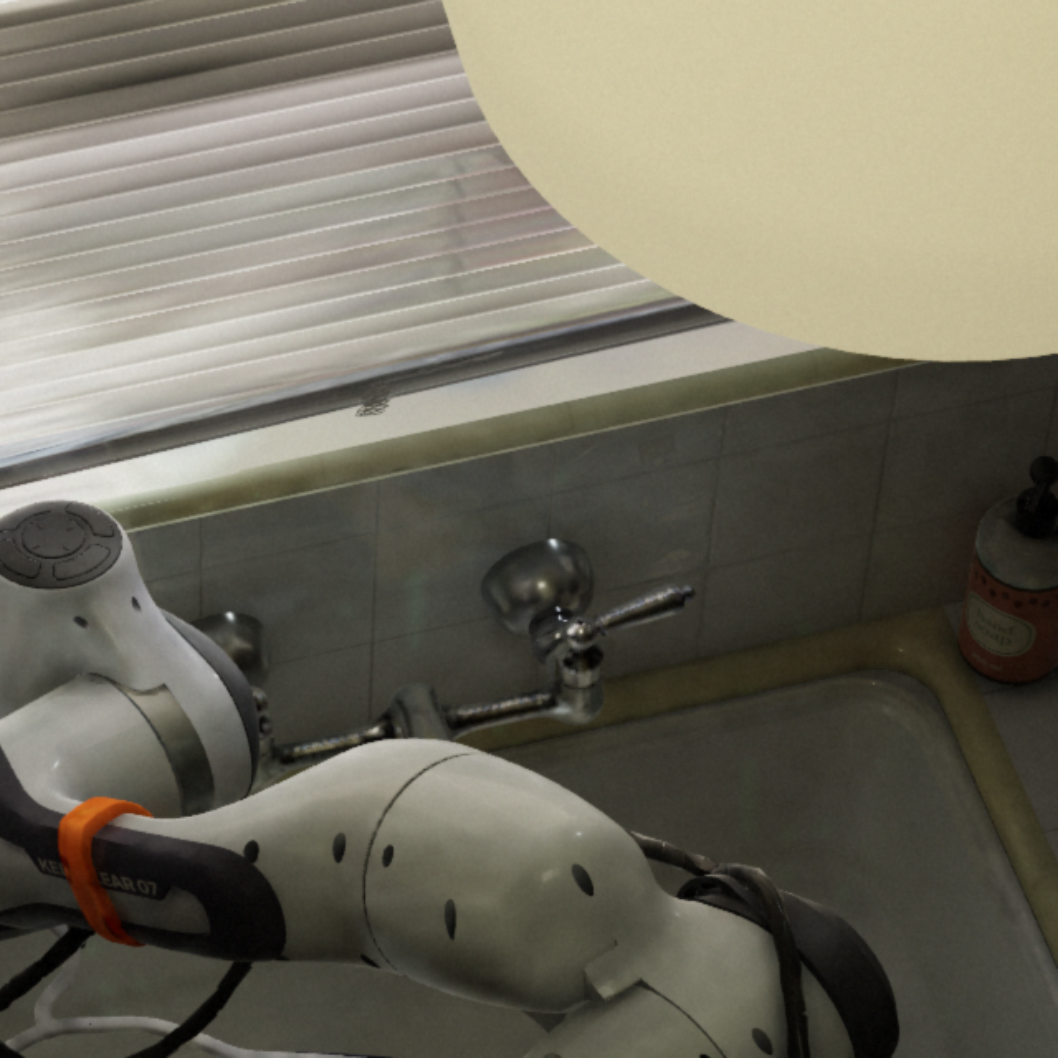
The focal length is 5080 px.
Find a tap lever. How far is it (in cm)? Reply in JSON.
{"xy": [670, 595], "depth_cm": 300.5}
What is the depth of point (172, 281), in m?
2.819
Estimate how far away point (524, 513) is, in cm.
305.5
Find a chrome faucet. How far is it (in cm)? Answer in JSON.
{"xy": [521, 582], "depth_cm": 307.2}
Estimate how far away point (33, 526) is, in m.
2.559
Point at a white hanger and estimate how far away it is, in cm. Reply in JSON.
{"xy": [45, 1027], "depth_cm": 277.5}
